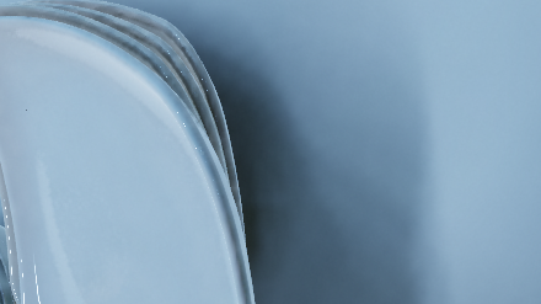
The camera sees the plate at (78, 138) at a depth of 0.217 m.
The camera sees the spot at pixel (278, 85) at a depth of 0.180 m.
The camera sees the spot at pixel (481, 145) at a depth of 0.135 m.
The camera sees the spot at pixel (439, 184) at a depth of 0.146 m.
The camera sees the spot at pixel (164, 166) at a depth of 0.163 m.
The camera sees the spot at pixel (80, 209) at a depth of 0.237 m.
